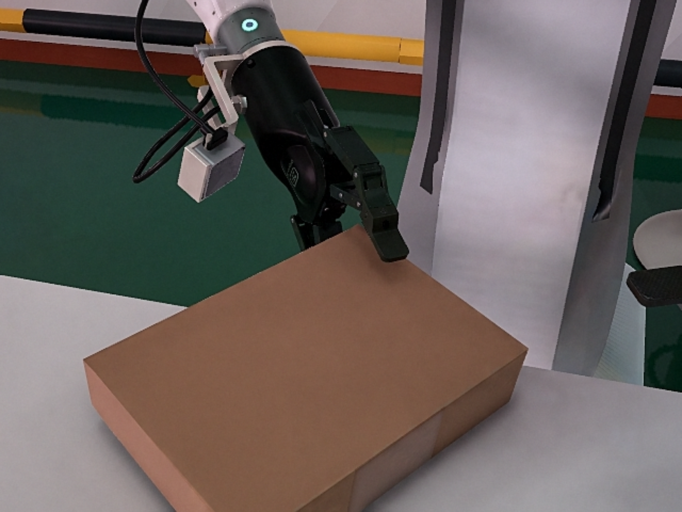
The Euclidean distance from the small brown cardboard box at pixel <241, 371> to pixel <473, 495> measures seventeen centimetres.
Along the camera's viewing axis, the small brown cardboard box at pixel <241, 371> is fifty-five centimetres out.
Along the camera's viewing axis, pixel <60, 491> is fifty-five centimetres out.
